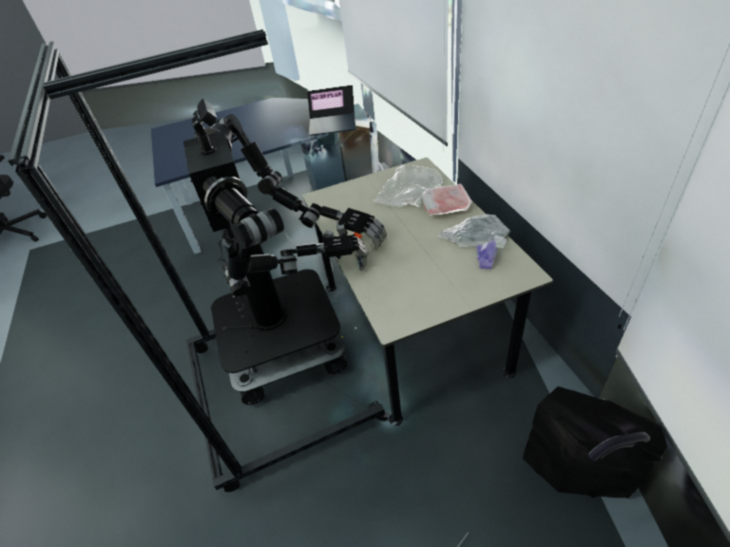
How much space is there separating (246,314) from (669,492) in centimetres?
209.1

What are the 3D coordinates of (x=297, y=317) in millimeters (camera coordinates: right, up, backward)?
(-359, -237, -2518)

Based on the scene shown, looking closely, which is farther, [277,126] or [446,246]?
[277,126]

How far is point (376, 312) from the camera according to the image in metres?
1.998

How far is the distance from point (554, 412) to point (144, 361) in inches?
93.96

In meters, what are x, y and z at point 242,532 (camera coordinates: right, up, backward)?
(-0.560, -1.187, -2.151)

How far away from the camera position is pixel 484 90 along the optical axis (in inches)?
98.10

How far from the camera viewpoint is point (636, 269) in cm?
186.8

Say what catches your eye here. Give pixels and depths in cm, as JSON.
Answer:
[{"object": "electronic display", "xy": [332, 103], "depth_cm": 346.8}, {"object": "clear plastic bag", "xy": [406, 189], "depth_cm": 253.7}, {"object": "red package", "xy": [451, 199], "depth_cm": 239.2}, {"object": "purple package", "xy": [485, 252], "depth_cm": 212.0}]

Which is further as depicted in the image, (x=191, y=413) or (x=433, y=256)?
(x=433, y=256)

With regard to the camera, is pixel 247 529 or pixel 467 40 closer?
pixel 247 529

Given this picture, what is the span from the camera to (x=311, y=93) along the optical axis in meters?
3.430

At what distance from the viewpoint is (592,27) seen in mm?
1689

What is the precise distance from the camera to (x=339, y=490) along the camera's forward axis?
7.347ft

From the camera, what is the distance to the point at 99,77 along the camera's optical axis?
1416mm

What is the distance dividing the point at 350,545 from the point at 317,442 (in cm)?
47.4

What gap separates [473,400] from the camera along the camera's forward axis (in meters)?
2.504

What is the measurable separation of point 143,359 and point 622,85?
2.903 m
